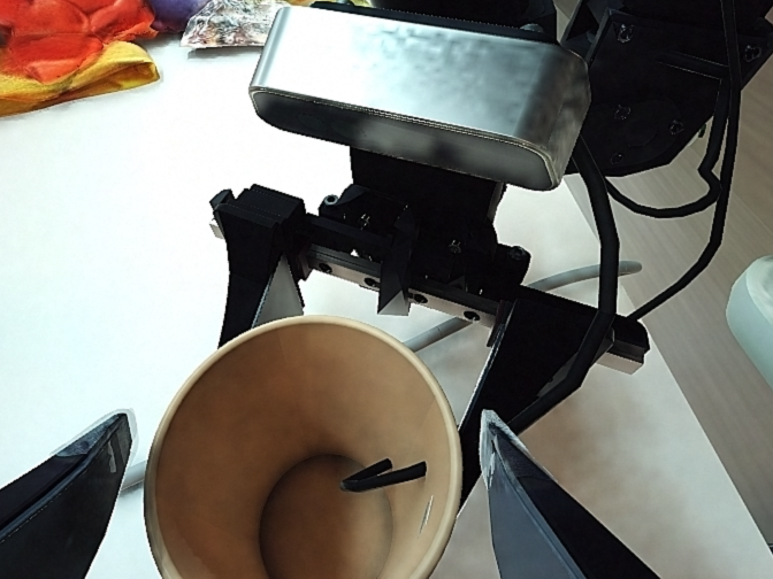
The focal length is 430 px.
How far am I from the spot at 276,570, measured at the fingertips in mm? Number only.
97
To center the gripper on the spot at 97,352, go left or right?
left
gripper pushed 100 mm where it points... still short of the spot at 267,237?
No
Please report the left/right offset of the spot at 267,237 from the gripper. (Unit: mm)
left by 20
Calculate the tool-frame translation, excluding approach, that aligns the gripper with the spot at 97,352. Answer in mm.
left by 133, down by 59
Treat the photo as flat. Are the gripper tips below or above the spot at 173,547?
Above
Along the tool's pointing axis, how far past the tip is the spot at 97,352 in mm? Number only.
119
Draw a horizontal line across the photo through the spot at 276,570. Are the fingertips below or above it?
Above
